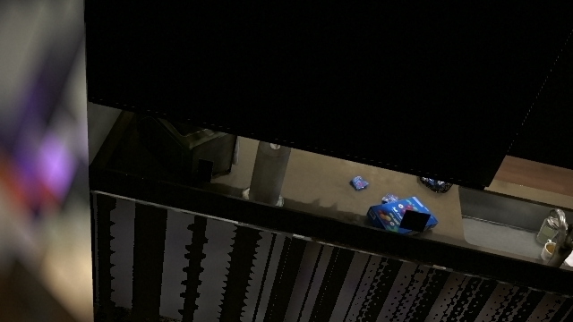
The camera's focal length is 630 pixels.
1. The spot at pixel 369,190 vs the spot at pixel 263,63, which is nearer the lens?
spot at pixel 263,63
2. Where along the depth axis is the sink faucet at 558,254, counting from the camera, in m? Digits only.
2.59
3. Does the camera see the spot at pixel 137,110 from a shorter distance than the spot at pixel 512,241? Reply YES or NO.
YES
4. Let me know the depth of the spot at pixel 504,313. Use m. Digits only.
2.74
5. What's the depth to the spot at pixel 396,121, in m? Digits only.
2.18
